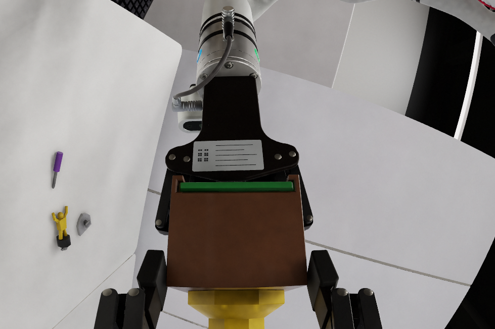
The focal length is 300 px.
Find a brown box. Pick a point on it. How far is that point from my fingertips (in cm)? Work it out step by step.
Where the fingertips would meet: pixel (237, 269), depth: about 12.3 cm
Brown box: pixel (198, 242), depth: about 12.0 cm
Ahead = object depth - fingertip depth = 12.0 - 12.3 = -0.3 cm
Right of the fingertips: about -1.6 cm
Down from the fingertips: about -1.2 cm
Distance = sqrt(ahead^2 + right^2 + down^2) = sqrt((-0.3)^2 + (-1.6)^2 + (-1.2)^2) = 2.0 cm
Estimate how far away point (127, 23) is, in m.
0.430
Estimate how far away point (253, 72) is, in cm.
23.2
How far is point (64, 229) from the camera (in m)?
0.430
